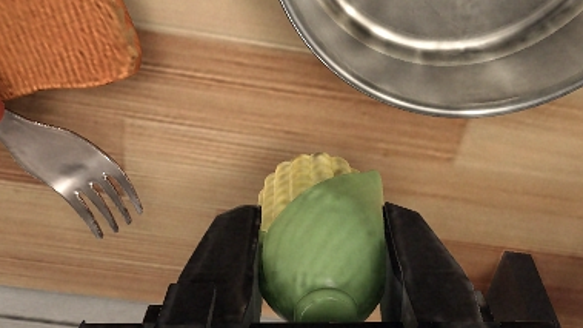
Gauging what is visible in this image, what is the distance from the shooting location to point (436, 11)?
5.97 inches

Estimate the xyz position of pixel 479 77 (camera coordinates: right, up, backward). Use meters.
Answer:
(0.049, 0.022, -0.147)

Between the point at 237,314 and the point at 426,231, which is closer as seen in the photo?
the point at 237,314

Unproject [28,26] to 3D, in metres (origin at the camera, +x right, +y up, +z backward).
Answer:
(-0.069, 0.036, -0.152)

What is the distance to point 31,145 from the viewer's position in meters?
0.175

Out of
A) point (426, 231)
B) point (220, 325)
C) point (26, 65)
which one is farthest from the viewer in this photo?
point (26, 65)

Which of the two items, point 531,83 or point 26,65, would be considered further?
point 26,65

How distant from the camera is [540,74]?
0.139 metres

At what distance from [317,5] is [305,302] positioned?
0.239 feet

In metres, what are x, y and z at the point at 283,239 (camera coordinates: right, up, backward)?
(-0.002, -0.017, -0.131)

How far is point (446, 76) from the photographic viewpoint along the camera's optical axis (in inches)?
5.89

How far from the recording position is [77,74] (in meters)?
0.157

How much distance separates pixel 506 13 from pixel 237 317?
105mm

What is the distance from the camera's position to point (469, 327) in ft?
0.349

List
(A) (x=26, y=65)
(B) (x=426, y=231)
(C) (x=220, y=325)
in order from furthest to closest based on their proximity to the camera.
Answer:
1. (A) (x=26, y=65)
2. (B) (x=426, y=231)
3. (C) (x=220, y=325)

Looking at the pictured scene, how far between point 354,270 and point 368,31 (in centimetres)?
6.6

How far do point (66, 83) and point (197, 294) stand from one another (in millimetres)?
77

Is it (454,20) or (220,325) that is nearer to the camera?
(220,325)

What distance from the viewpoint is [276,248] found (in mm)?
131

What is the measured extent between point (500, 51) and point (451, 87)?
0.071ft

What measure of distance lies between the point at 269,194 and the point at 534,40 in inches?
3.22

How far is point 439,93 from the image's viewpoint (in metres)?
0.142

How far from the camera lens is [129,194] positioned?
0.604 feet
